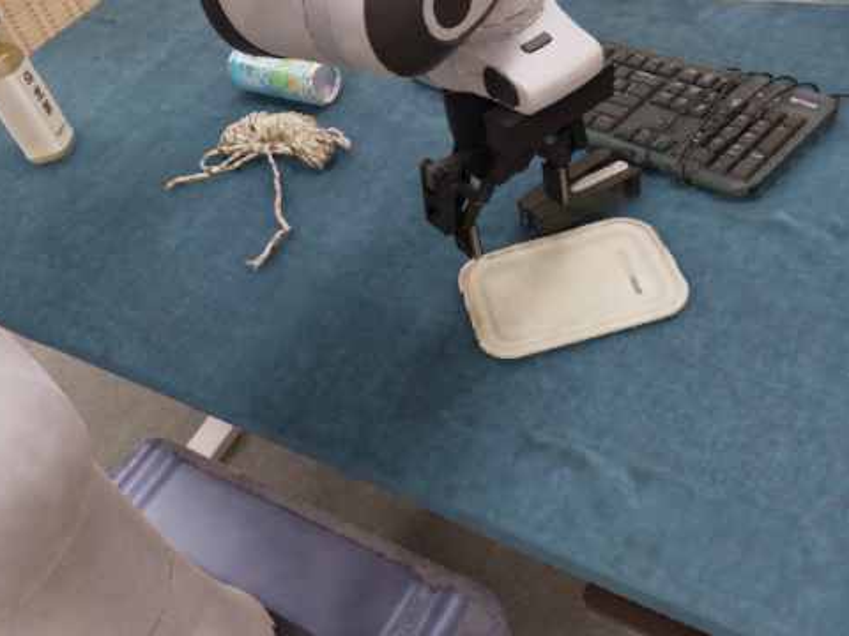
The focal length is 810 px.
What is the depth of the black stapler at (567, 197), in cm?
75.0
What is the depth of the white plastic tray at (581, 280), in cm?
68.0
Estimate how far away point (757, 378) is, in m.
0.592
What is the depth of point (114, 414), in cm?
181.2
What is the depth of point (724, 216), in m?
0.708
